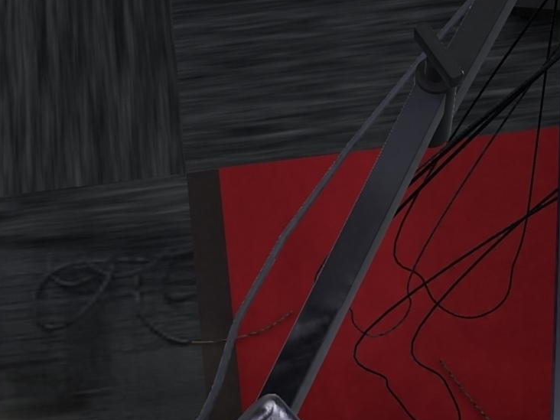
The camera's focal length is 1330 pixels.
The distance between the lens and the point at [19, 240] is 2.01 m.
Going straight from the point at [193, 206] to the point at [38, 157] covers 0.26 m.
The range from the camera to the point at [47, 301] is 1.96 m.
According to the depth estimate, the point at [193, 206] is 2.02 m from the camera.
